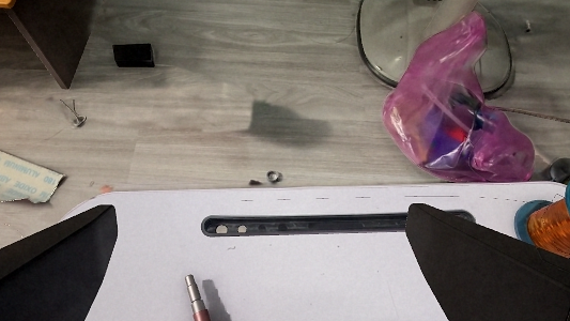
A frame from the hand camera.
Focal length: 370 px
Query: If you measured straight from the pink plastic bag at pixel 448,85 to the beige sandpaper sheet at pixel 10,182 with a ruler, what would you get? Answer in inches.
Result: 30.4 inches
Query: Can you tell how far the point at 442,196 is from the camera? Answer in inches.
Result: 16.3 inches
Query: distance from camera to the beige sandpaper sheet at pixel 10,182? Answer in inches.
Result: 24.8 inches
Query: The point at 448,216 vs the pink plastic bag at pixel 448,85: is the first one nearer the camera? Write 1 for yes and 0 for no.
Result: 1
Query: how about the point at 506,166, is it farther than 16 inches from the camera
Write 1 for yes and 0 for no.
Result: 1
Query: How much distance separates the camera from the point at 227,288? Answer in inches.
Result: 13.9 inches
Query: Tell me how far into the scene the point at 59,316 sits, measured from the camera. Answer in inches.
Result: 3.0 inches
